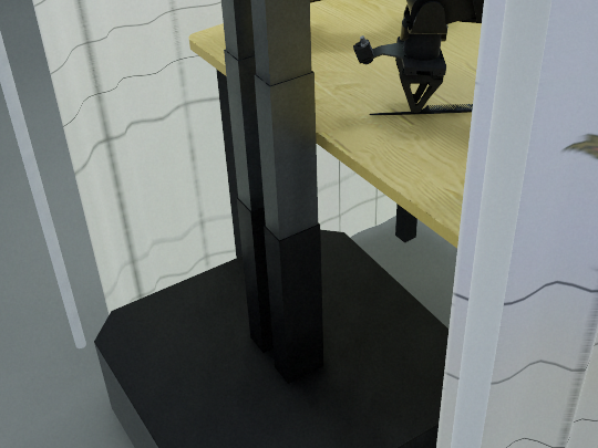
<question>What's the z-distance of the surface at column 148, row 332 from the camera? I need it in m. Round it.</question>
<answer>1.7 meters</answer>
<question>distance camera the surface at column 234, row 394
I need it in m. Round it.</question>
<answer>1.6 meters</answer>
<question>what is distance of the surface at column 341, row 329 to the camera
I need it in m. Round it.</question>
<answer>1.7 meters</answer>
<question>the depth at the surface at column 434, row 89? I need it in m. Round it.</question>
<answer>1.3 meters</answer>
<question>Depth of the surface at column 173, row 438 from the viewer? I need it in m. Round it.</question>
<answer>1.5 meters</answer>
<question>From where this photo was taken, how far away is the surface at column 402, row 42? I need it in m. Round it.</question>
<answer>1.3 meters</answer>
